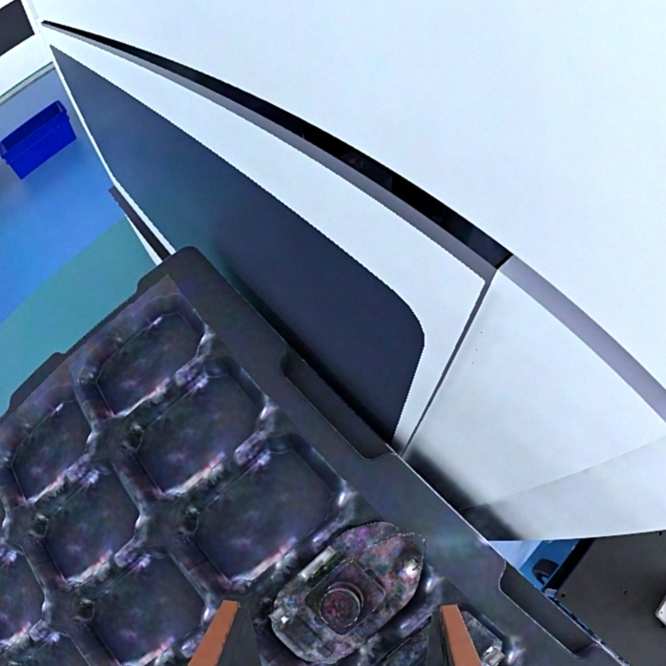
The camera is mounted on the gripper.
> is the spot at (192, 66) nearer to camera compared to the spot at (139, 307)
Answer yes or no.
Yes
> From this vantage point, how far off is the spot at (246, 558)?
6.0 inches
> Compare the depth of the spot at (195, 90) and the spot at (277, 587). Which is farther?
The spot at (277, 587)
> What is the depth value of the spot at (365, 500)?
6.1 inches
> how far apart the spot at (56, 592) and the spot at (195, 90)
8.8 inches
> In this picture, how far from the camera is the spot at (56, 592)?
5.3 inches
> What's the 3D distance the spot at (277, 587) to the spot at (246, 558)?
0.8 inches
